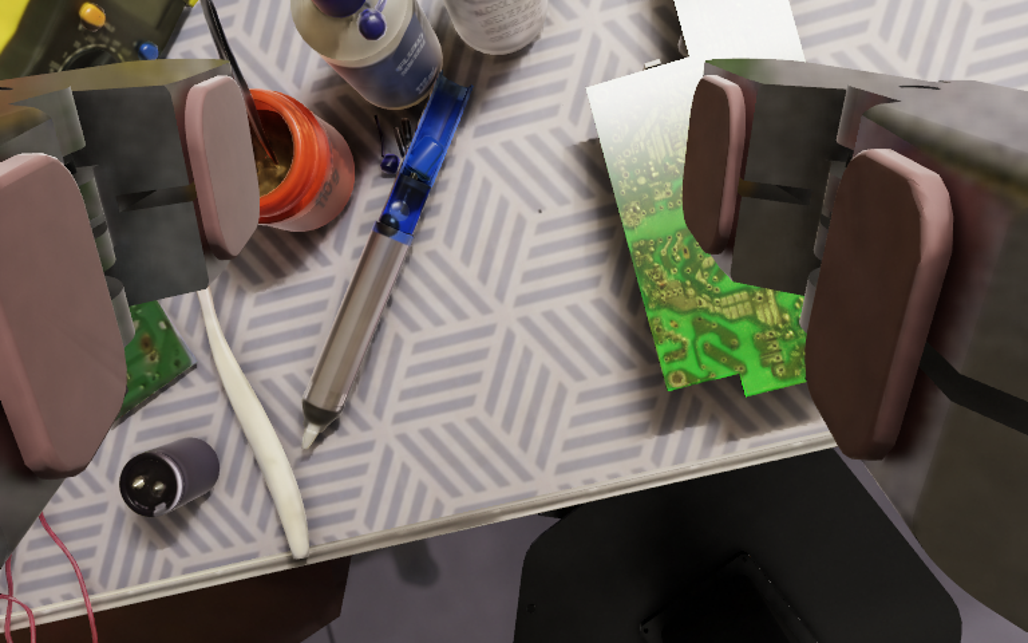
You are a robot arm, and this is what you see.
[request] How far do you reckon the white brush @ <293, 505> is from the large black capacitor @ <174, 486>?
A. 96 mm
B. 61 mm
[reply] B. 61 mm
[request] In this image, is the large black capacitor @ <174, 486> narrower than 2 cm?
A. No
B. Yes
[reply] A. No
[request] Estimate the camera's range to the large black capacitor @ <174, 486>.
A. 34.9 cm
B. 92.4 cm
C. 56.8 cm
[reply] A. 34.9 cm
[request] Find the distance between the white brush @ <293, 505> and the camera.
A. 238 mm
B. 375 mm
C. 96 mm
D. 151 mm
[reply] B. 375 mm
